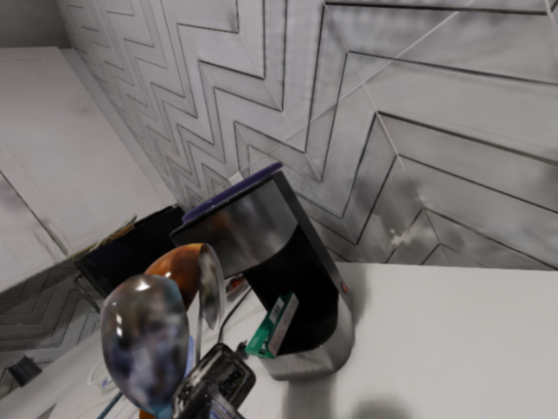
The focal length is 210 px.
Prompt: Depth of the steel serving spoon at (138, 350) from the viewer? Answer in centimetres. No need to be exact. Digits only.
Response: 15

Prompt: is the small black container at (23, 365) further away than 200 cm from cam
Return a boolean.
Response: False

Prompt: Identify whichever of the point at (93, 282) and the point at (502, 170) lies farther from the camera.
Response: point at (93, 282)

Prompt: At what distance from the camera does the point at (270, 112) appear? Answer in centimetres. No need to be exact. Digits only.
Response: 40

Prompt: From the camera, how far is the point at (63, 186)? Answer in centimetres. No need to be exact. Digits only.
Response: 99

